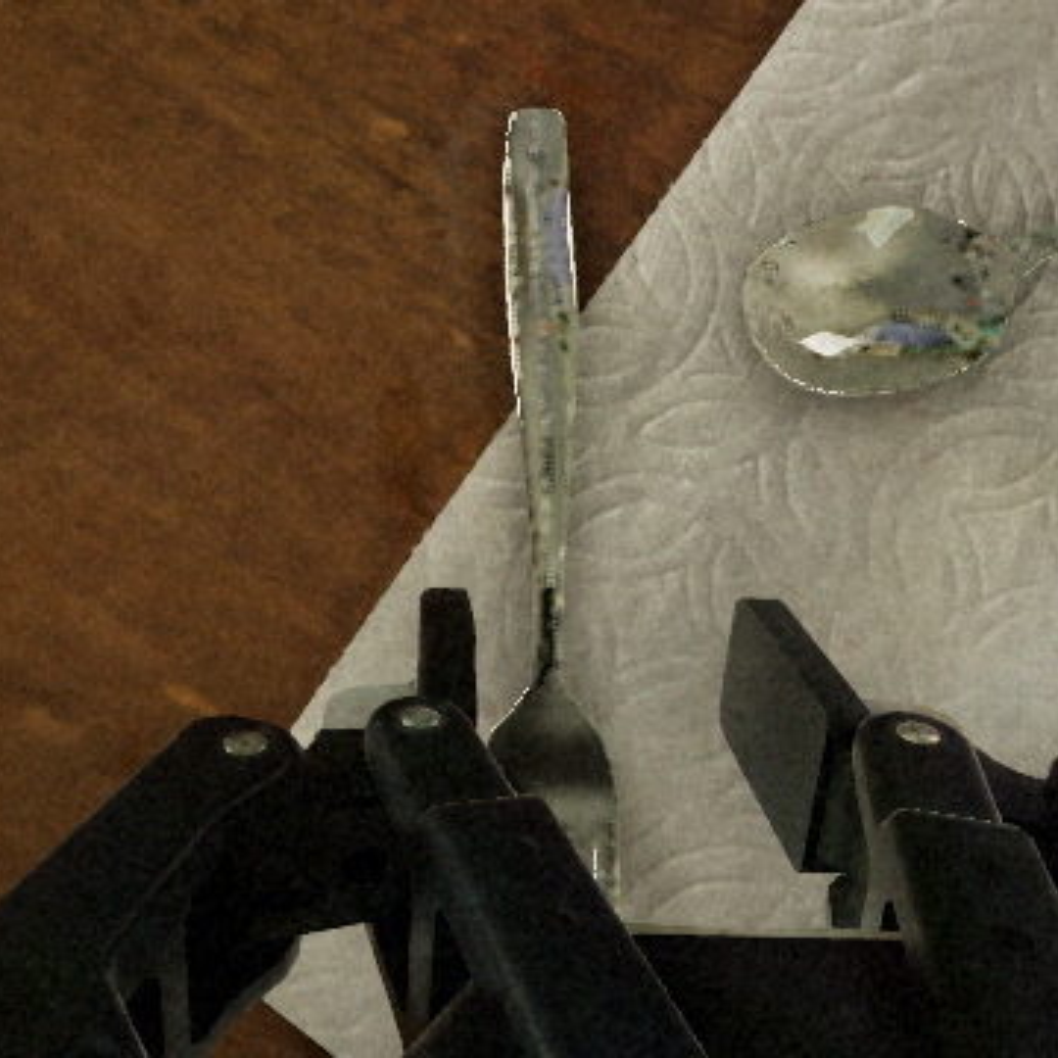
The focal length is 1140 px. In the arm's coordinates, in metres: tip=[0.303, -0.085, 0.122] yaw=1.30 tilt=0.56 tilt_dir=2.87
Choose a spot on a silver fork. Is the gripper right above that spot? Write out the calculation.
Silver fork: at (568, 762)
Going straight down, the gripper lands at: (550, 673)
Error right in the image ≈ 0.004 m
Error up in the image ≈ -0.017 m
Image right, in the arm's axes = (cos(yaw), sin(yaw)) = (cos(1.30), sin(1.30)) = (0.267, 0.964)
Image up, in the arm's axes = (-sin(yaw), cos(yaw)) = (-0.964, 0.267)
Move = error right × image right + error up × image up = 0.004 × (0.267, 0.964) + (-0.017) × (-0.964, 0.267) = (0.017, -0.001) m
Target = tip + move = (0.303, -0.085) + (0.017, -0.001) = (0.320, -0.086) m
Distance to move = √(0.017² + (-0.001)²) = 0.017 m
Lined up (within 0.02 m)? 0.017 < 0.02, so yes
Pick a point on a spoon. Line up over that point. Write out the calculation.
Spoon: at (812, 304)
Going straight down, the gripper lands at: (550, 673)
Error right in the image ≈ 0.052 m
Error up in the image ≈ 0.075 m
Image right, in the arm's axes = (cos(yaw), sin(yaw)) = (cos(1.30), sin(1.30)) = (0.267, 0.964)
Image up, in the arm's axes = (-sin(yaw), cos(yaw)) = (-0.964, 0.267)
Move = error right × image right + error up × image up = 0.052 × (0.267, 0.964) + 0.075 × (-0.964, 0.267) = (-0.058, 0.070) m
Target = tip + move = (0.303, -0.085) + (-0.058, 0.070) = (0.245, -0.015) m
Distance to move = √((-0.058)² + 0.070²) = 0.091 m
Lined up before the move (within 0.02 m)? 0.091 ≥ 0.02, so no
